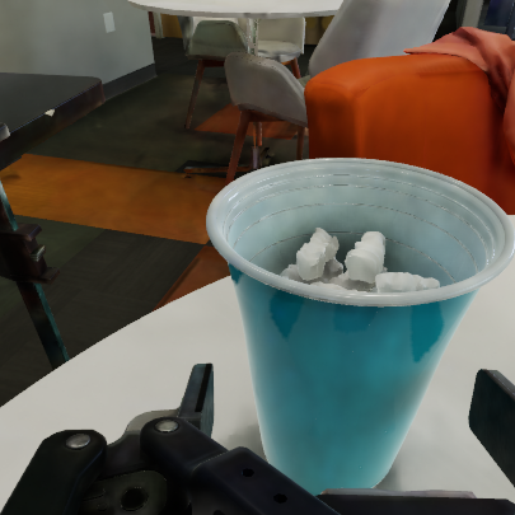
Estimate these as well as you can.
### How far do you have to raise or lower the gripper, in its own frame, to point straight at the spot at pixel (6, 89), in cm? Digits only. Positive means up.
+13.1

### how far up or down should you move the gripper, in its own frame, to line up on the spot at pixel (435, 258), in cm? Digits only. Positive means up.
+3.7

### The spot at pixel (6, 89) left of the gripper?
Yes.

